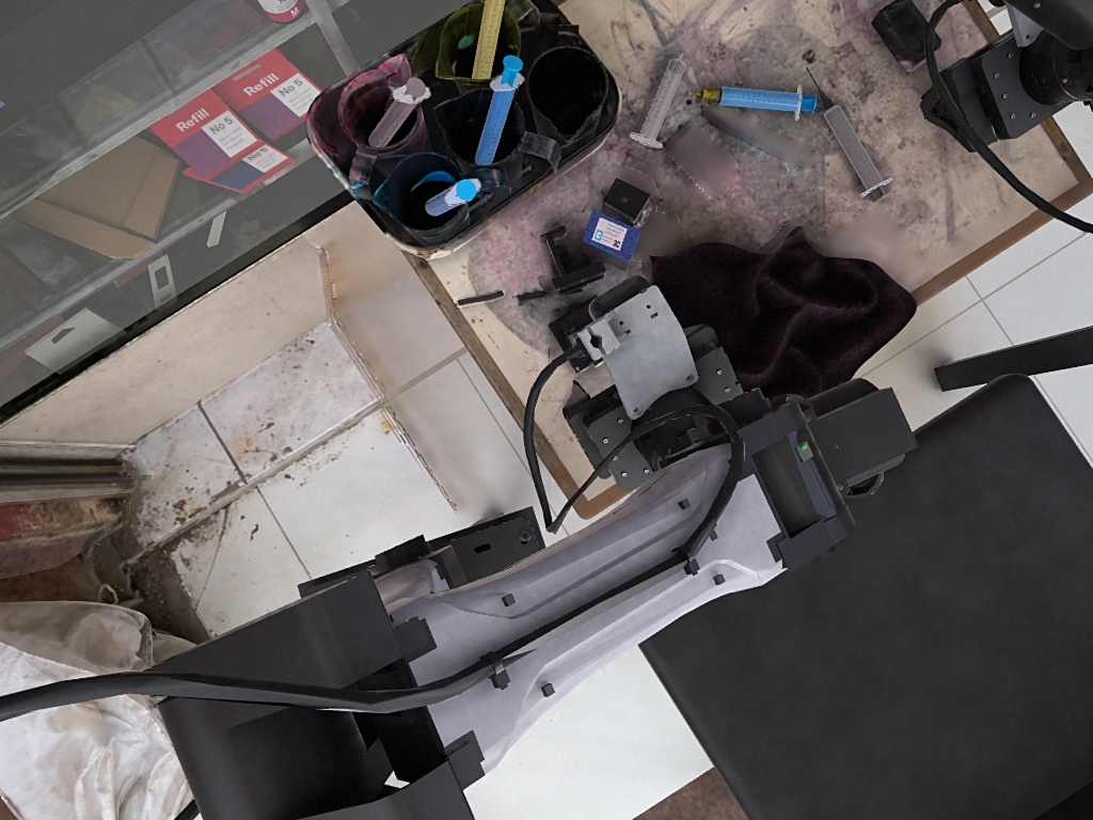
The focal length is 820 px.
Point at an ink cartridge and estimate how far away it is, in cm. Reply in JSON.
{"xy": [604, 238], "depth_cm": 67.1}
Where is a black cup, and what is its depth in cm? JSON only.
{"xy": [567, 81], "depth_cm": 69.1}
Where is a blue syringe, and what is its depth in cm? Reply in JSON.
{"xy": [494, 125], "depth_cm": 64.7}
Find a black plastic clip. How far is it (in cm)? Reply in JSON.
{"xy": [592, 276], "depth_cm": 69.4}
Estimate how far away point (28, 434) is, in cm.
104.1
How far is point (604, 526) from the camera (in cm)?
32.6
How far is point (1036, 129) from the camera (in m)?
0.711
